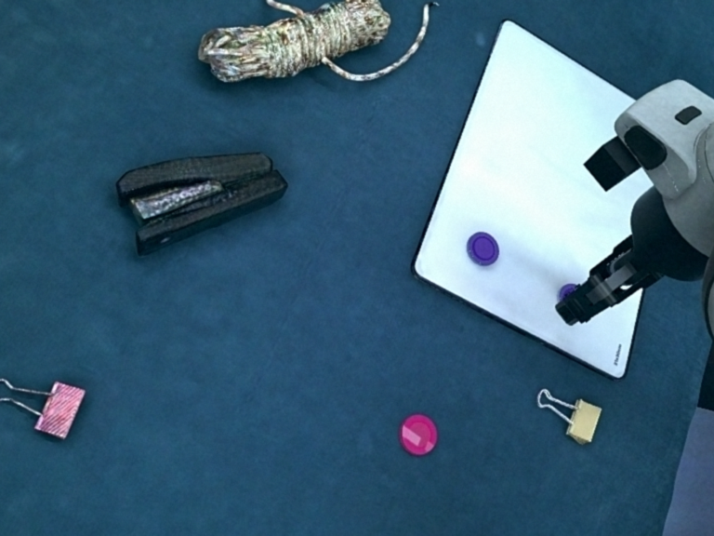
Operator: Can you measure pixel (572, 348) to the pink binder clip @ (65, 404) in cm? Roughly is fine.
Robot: 42
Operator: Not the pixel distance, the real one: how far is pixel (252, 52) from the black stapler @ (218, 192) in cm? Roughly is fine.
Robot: 12
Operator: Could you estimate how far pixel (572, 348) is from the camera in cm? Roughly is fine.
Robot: 69
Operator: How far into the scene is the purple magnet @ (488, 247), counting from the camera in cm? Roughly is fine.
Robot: 68
